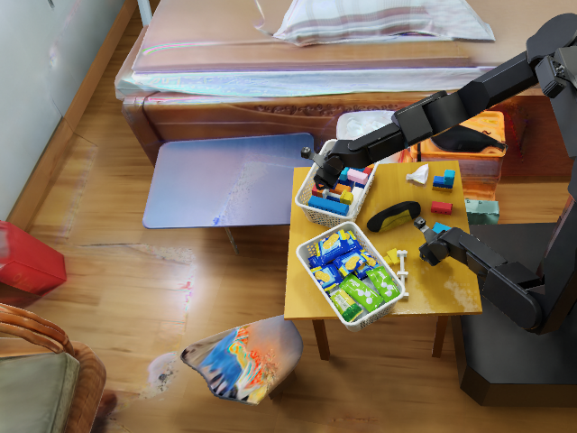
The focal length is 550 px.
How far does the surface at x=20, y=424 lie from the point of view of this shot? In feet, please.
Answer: The camera is 5.4 feet from the surface at x=20, y=424.
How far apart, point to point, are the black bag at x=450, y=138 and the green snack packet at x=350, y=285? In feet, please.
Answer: Straight line: 2.5 feet.
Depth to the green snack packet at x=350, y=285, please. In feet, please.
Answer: Depth: 5.2 feet.
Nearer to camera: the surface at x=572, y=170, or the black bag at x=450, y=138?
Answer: The surface at x=572, y=170, it seems.
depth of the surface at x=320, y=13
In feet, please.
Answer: About 7.2 feet.
